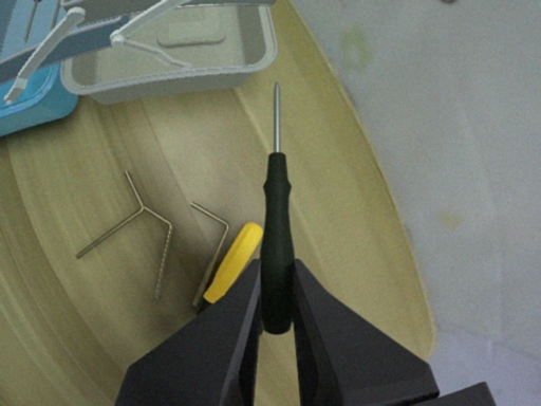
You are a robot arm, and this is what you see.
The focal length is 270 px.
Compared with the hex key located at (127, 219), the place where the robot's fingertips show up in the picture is lower.
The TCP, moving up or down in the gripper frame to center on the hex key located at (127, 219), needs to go 28 mm down.
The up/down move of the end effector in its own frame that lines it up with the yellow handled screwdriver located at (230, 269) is 70 mm down.
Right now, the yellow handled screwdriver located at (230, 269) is 111 mm from the gripper tips.
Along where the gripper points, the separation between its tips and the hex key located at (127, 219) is 84 mm.
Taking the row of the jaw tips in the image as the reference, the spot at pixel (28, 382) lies below it.
